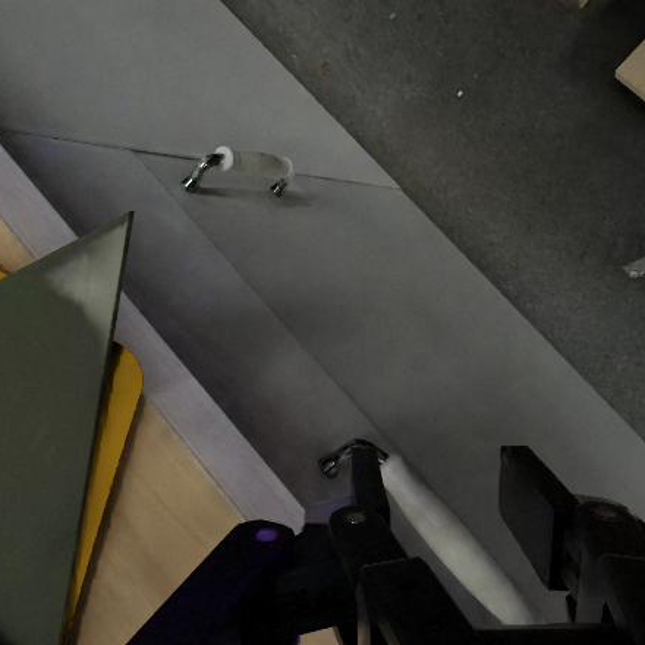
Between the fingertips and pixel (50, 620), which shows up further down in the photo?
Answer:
pixel (50, 620)
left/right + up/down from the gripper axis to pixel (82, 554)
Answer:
left: 0.128 m and down: 0.056 m
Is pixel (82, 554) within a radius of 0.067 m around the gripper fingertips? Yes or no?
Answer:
no
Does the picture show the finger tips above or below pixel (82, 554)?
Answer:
above
